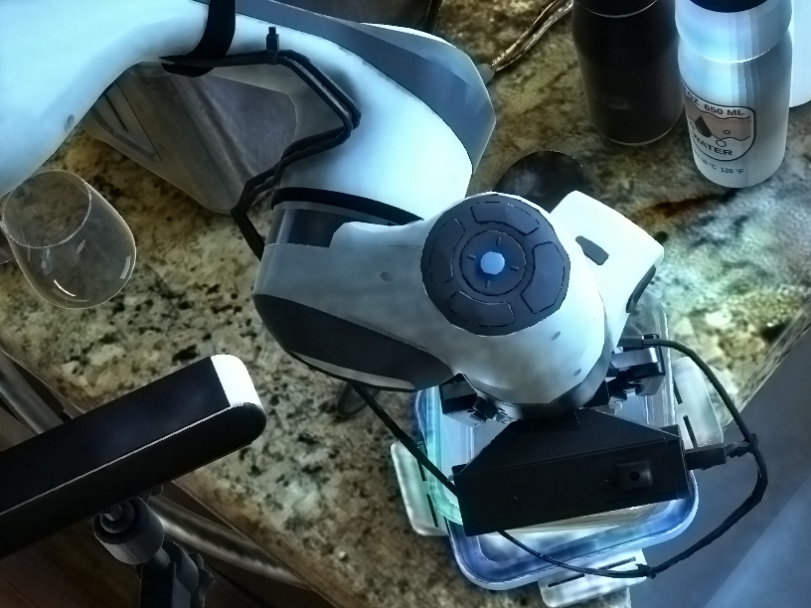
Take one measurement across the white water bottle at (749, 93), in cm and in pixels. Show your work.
True span ~ 7.2 cm
Opposite edges: (683, 93), (790, 93)
Apparent span = 790 - 683 = 107 px
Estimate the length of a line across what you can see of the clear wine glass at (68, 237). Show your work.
True span ~ 8.0 cm
Opposite edges: (23, 275), (110, 204)
Apparent span = sqrt((110 - 23)**2 + (275 - 204)**2) = 112 px
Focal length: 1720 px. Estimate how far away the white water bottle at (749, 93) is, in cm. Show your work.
Distance from the camera = focal length * true span / apparent span = 1720 * 7.2 / 107 = 115.7 cm
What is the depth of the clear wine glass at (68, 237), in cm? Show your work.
Distance from the camera = focal length * true span / apparent span = 1720 * 8.0 / 112 = 122.9 cm
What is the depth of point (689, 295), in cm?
121.7
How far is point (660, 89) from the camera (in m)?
1.210
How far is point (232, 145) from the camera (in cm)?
122.2
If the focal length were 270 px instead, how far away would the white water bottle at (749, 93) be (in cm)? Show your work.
Distance from the camera = focal length * true span / apparent span = 270 * 7.2 / 107 = 18.2 cm
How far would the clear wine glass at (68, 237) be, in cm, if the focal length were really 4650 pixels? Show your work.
Distance from the camera = focal length * true span / apparent span = 4650 * 8.0 / 112 = 332.1 cm
